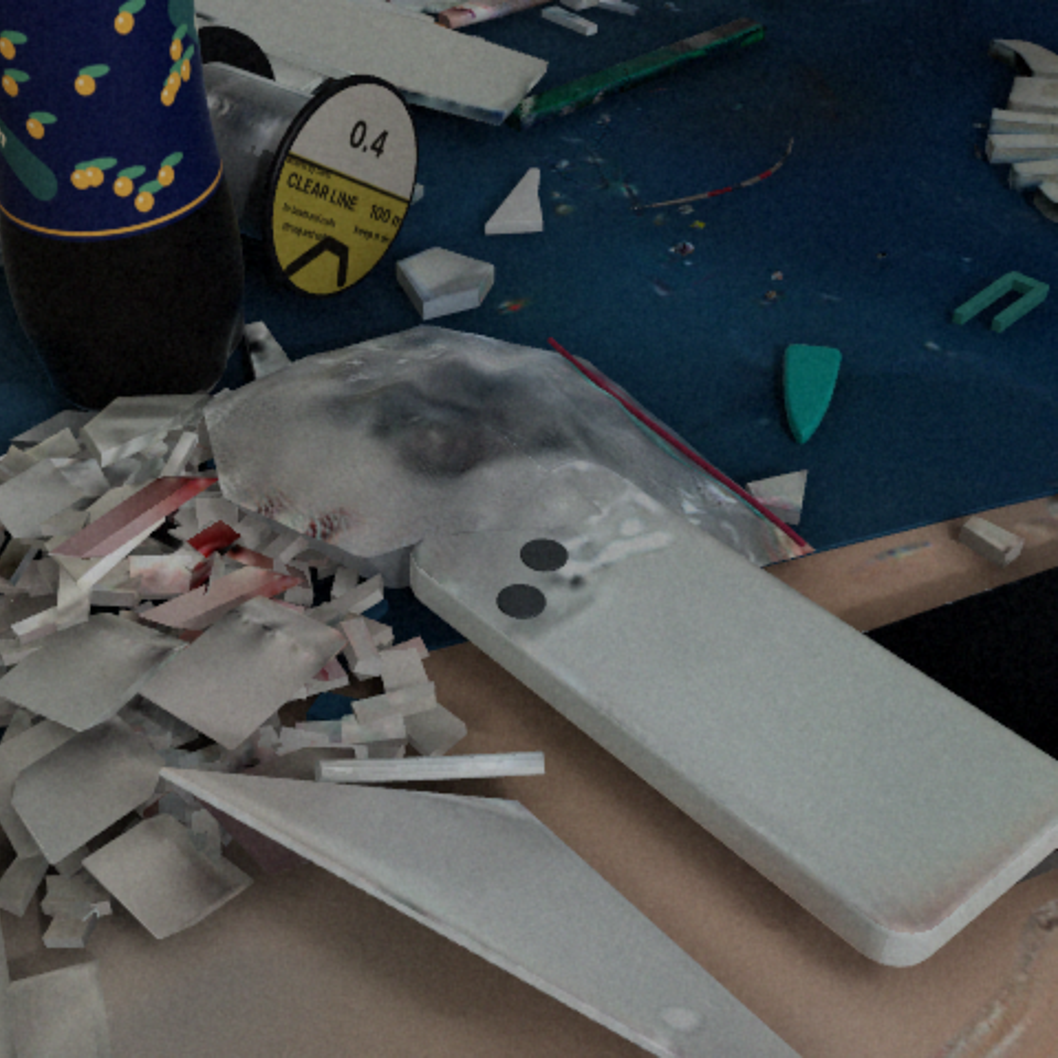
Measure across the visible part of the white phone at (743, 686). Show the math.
Actual size ≈ 12.9 cm
Opposite edges: (545, 529), (1003, 892)
Size in pixels = √((1003 - 545)² + (892 - 529)²) = 584 px
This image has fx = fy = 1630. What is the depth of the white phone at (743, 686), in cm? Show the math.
Distance = focal length × actual size / size in pixels = 1630 × 12.9 / 584 = 36.0 cm
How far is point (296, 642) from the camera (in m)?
0.369
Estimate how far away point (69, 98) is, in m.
0.398
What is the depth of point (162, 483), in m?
0.393
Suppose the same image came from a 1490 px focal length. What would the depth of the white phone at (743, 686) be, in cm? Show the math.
Distance = focal length × actual size / size in pixels = 1490 × 12.9 / 584 = 32.9 cm
